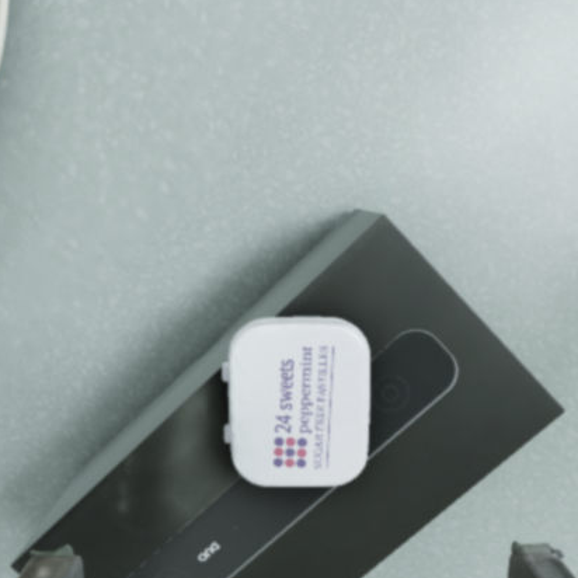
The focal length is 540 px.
- Is the breadth of the small white container near column 309, row 359 smaller than 7 centimetres? Return a boolean.
- True
- Tell me the distance from the viewpoint to the small white container near column 309, row 359. I need it in cm.
- 18.0 centimetres
